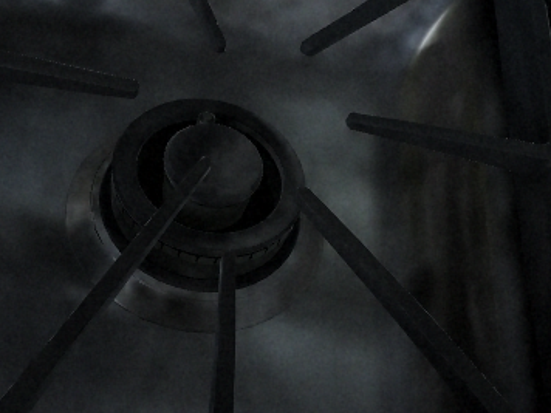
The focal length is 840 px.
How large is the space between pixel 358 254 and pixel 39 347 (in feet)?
0.392

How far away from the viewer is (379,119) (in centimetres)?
29.0

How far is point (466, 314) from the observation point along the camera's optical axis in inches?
12.11

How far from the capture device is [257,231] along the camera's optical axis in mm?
298

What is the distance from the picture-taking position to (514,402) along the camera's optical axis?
0.278 meters

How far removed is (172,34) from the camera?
387 mm

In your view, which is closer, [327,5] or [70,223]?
[70,223]

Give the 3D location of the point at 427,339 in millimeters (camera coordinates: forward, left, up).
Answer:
(245, -45, -39)

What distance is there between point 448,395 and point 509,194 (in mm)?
81

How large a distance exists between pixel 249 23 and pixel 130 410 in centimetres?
19.2

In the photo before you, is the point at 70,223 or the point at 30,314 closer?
the point at 30,314

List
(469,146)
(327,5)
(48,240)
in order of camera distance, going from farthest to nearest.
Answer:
(327,5) > (48,240) > (469,146)

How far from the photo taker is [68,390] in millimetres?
289

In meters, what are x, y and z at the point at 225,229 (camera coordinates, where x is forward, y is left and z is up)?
(0.317, 0.019, -0.009)

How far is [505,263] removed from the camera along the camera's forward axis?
0.307 metres

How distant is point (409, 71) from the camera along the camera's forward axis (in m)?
0.393

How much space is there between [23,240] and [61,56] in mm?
93

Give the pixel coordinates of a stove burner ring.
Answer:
(155,115)
